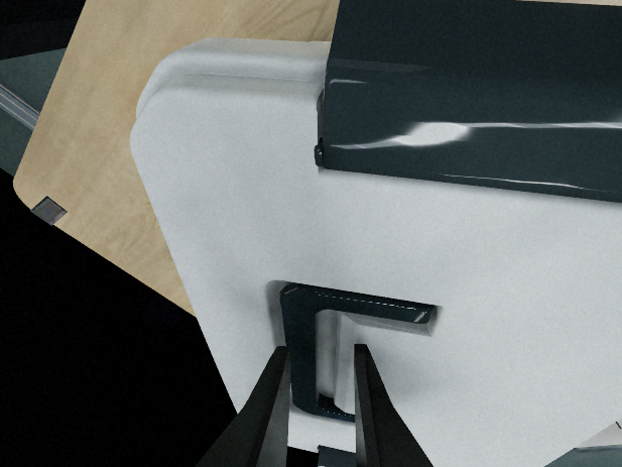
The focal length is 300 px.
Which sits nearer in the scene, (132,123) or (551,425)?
(551,425)

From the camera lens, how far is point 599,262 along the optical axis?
2.72 inches

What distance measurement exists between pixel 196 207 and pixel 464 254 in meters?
0.07

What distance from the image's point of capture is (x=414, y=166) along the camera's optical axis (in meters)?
0.07

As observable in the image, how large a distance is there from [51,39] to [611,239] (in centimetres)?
45.5

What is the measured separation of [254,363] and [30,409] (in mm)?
1297

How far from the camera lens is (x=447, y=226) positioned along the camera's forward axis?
0.07 metres

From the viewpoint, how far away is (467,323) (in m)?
0.09

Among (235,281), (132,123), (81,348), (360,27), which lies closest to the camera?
(360,27)

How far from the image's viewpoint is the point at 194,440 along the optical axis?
4.023 feet

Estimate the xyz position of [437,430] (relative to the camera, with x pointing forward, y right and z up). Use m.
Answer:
(0.151, 0.063, -0.097)

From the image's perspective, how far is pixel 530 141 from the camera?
0.06 meters

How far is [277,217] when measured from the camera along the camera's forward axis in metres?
0.08

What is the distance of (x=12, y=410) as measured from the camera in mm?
1026

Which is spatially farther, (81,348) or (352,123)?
(81,348)

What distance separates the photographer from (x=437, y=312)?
9.7 cm

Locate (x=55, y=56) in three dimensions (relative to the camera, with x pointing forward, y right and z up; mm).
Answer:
(905, -719, 506)

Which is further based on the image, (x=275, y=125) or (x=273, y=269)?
(x=273, y=269)

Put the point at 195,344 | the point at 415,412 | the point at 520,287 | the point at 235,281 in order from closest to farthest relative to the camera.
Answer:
the point at 520,287 → the point at 235,281 → the point at 415,412 → the point at 195,344

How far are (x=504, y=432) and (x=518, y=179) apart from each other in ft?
0.45

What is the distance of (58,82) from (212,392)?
4.454 ft

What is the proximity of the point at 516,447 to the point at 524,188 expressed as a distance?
0.495 ft

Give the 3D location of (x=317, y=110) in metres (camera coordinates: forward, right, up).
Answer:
(0.062, 0.001, 0.026)
